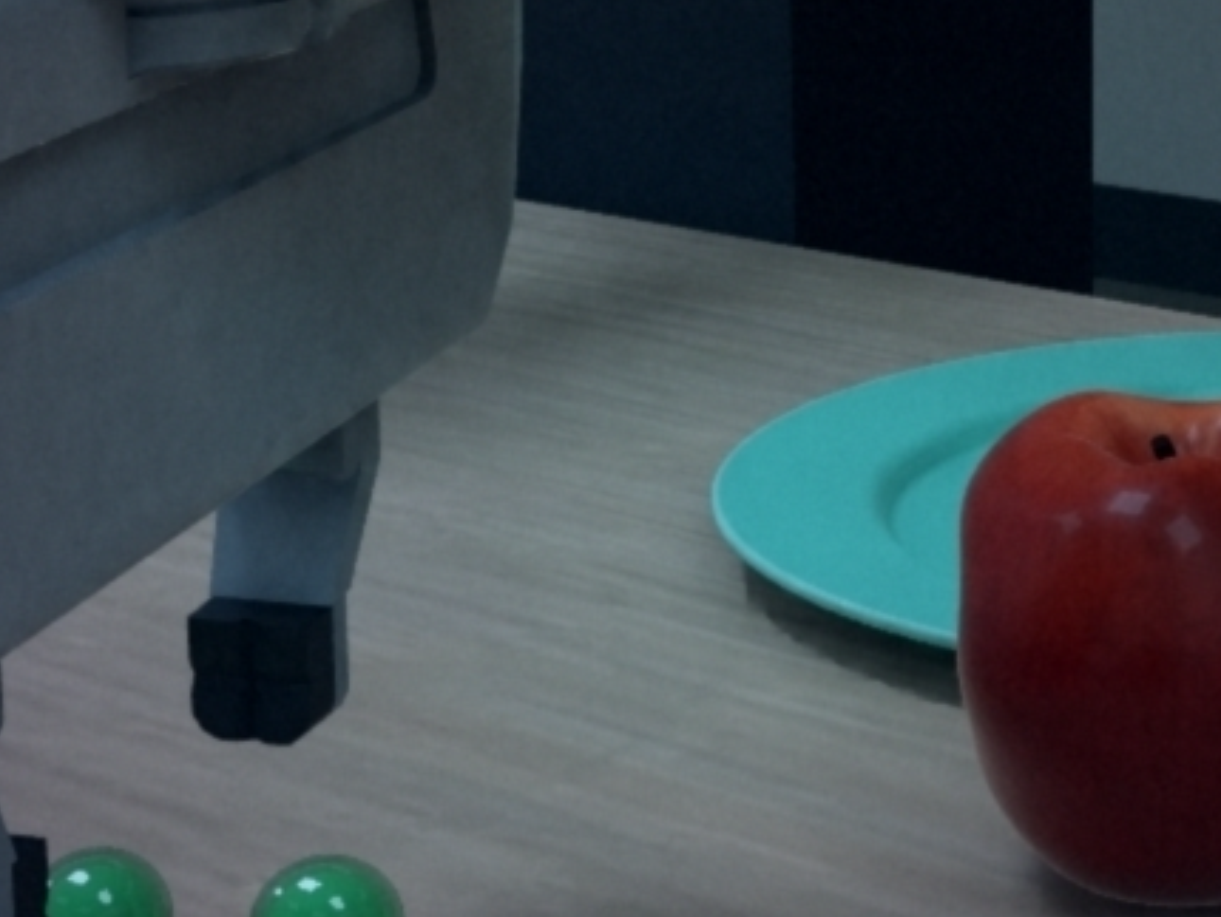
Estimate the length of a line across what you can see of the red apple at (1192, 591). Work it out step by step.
Physical size ≈ 7.7 cm
Opposite edges: (1192, 401), (1192, 905)
Apparent size = 905 - 401 = 504 px
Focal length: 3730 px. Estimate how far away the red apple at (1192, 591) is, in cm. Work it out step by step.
Depth = focal length · physical size / apparent size = 3730 · 7.7 / 504 = 57.0 cm
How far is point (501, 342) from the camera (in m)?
0.915
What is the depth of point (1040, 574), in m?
0.536
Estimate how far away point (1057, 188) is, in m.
1.192
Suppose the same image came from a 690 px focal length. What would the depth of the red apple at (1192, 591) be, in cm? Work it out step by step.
Depth = focal length · physical size / apparent size = 690 · 7.7 / 504 = 10.5 cm
